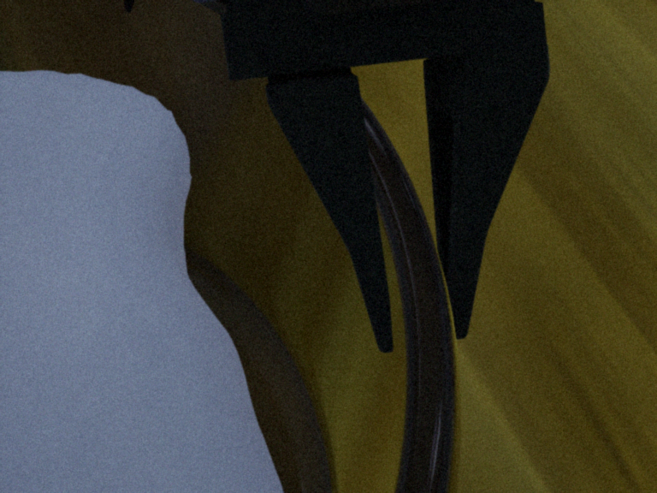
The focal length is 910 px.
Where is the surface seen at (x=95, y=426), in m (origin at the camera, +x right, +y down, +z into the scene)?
(-0.073, 0.056, 0.284)

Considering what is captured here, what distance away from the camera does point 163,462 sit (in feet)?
0.943

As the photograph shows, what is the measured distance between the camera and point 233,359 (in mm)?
308

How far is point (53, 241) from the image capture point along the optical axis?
0.999 ft

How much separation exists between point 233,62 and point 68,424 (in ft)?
0.465

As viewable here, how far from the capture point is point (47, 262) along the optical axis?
0.301 metres

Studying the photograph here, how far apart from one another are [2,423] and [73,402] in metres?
0.027

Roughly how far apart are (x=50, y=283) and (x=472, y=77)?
0.163 m

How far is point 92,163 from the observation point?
32.3 centimetres

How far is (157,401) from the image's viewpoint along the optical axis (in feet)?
0.936

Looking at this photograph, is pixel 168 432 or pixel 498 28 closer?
pixel 498 28

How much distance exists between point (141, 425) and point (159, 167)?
0.319ft

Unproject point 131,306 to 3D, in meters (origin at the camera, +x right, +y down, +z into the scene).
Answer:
(-0.062, 0.019, 0.289)

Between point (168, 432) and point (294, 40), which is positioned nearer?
point (294, 40)

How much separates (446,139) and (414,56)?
5.7cm

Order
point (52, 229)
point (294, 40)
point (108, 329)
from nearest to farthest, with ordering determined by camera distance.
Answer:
point (294, 40) → point (108, 329) → point (52, 229)

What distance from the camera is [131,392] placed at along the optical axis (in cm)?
28.4

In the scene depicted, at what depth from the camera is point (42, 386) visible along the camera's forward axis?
288 millimetres

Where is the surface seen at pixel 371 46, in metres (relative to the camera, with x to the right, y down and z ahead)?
(0.009, -0.044, 0.200)

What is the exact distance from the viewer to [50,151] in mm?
327

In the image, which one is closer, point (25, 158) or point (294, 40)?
point (294, 40)

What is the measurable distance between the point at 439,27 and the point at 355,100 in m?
0.025

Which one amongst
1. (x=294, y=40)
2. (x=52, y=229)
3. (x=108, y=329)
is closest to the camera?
(x=294, y=40)
